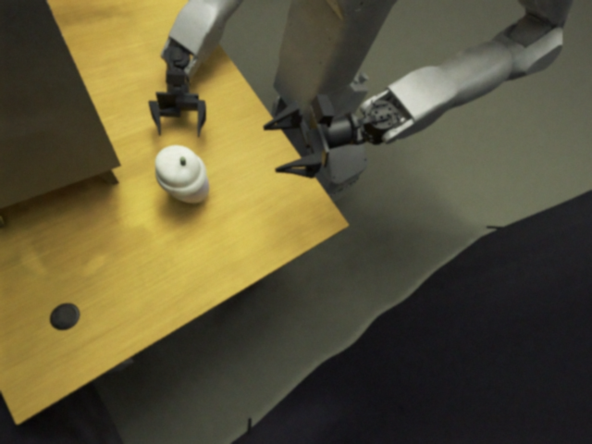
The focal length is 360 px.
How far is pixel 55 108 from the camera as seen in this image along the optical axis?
1.832 feet

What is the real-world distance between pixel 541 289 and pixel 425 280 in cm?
98.4

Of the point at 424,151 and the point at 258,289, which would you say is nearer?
the point at 258,289

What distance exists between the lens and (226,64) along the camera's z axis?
1091 mm

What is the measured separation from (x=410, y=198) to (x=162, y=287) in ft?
4.999

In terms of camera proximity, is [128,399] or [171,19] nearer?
[171,19]

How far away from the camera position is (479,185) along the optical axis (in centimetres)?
213.7

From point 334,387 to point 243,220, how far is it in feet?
2.071

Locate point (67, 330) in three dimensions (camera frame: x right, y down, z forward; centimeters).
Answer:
(-48.7, 23.2, 75.9)

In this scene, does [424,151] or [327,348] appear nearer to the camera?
[327,348]

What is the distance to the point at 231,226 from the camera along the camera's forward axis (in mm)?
921

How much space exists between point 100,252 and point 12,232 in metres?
0.190

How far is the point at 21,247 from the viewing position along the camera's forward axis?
31.18 inches

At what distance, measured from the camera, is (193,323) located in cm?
151.0

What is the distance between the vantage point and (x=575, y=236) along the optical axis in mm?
1052

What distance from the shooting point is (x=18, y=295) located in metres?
0.760

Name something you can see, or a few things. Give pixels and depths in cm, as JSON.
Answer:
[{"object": "plush toy", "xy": [190, 172], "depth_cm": 75.6}]

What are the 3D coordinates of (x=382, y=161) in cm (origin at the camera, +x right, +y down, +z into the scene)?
(49.4, -34.6, 202.9)
